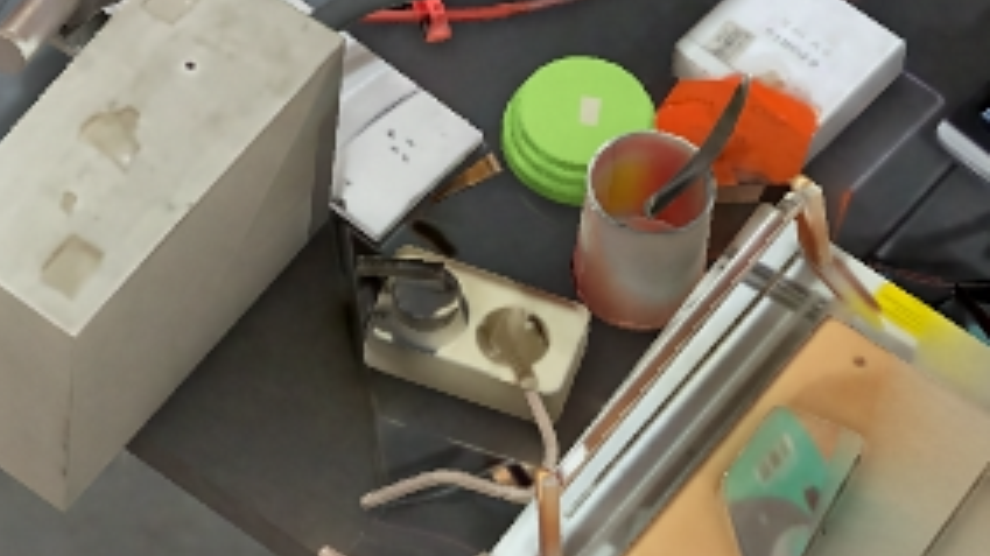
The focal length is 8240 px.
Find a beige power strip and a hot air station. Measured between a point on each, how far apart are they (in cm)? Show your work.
Beige power strip: at (428, 326), depth ~ 424.9 cm
Hot air station: at (134, 222), depth ~ 413.9 cm
Gap across the image ~ 17.0 cm
Depth gap = 424.9 - 413.9 = 11.0 cm
Distance = sqrt(gap across the image**2 + depth gap**2) = sqrt(17.0**2 + 11.0**2) = 20.2 cm
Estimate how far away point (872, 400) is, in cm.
416.5
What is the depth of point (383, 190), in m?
4.338
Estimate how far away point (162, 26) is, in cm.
421.6
